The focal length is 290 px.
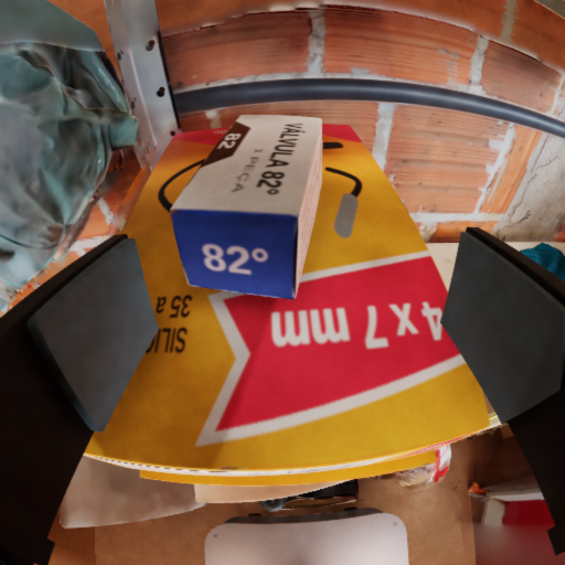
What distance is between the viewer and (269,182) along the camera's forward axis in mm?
77

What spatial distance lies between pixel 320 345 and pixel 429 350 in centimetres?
3.5

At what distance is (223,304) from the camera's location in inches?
3.79

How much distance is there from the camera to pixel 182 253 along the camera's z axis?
84 mm

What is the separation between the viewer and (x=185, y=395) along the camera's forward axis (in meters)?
0.077

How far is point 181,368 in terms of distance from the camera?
8.2 centimetres

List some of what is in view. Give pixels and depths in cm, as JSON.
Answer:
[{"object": "small box", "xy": [235, 221], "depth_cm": 7.1}]

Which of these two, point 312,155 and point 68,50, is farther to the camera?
point 68,50

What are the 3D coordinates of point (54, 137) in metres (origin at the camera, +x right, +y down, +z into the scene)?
(-0.114, -0.073, 0.104)

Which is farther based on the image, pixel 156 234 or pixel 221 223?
pixel 156 234

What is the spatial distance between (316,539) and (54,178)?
86.2 cm

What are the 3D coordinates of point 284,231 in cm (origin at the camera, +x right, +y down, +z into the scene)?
(0.0, -1.2, 7.0)

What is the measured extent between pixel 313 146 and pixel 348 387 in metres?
0.076

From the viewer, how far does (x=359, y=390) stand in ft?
0.251

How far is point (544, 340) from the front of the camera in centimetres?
3.6

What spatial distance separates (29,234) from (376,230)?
201 millimetres

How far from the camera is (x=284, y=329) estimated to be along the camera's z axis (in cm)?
9.0

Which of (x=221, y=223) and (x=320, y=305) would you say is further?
(x=320, y=305)
